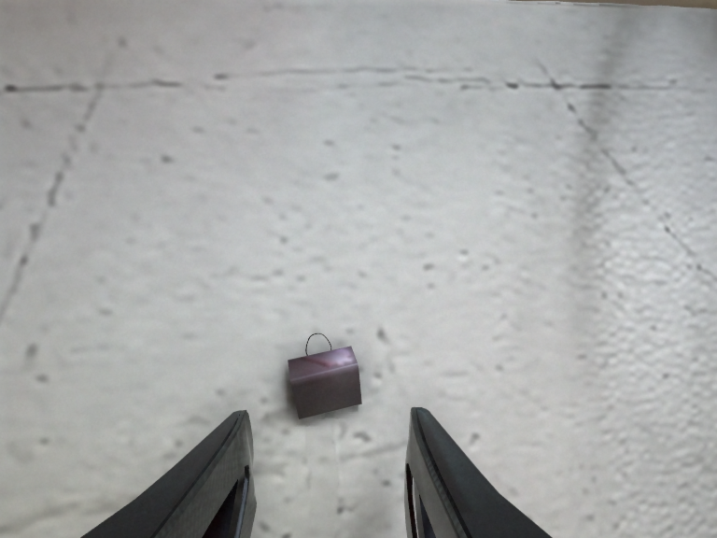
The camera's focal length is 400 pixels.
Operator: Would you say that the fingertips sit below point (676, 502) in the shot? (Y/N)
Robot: N
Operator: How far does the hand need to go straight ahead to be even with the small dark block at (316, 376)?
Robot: 1.6 centimeters
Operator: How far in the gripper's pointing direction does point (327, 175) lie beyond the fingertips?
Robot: 5.4 centimeters
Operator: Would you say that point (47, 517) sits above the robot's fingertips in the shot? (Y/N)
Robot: N
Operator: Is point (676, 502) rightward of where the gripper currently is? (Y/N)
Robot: Y
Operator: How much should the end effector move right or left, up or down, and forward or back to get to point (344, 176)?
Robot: Right: 0.4 centimeters, up: 5.1 centimeters and forward: 5.5 centimeters
